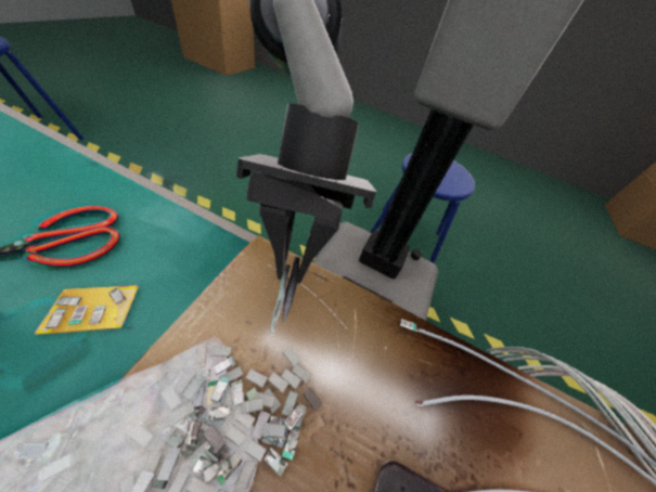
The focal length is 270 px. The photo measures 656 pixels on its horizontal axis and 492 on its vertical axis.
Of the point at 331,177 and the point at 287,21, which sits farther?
the point at 331,177

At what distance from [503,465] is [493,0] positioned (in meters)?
0.54

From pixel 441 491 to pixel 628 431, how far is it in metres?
0.20

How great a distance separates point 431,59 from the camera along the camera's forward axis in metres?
0.41

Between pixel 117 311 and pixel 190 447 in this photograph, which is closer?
pixel 190 447

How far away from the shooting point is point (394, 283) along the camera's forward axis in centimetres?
100.8

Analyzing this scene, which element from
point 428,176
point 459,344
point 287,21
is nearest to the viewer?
point 287,21

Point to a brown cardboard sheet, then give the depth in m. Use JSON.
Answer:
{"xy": [436, 441], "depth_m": 0.235}

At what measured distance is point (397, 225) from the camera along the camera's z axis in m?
0.83

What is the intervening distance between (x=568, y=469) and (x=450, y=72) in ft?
1.68

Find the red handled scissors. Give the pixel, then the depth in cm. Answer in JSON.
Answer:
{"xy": [90, 229], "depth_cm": 30.8}

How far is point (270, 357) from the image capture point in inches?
10.13

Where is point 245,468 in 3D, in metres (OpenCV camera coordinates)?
(-0.056, 0.155, 0.209)

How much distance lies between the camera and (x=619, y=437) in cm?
24.5

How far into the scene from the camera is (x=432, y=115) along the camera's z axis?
0.57m

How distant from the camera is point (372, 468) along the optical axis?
220 mm

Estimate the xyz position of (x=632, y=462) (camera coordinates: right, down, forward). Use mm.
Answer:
(279, 195, 242)

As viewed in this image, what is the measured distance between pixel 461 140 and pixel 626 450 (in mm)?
554

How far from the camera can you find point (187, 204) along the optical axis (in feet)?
1.18
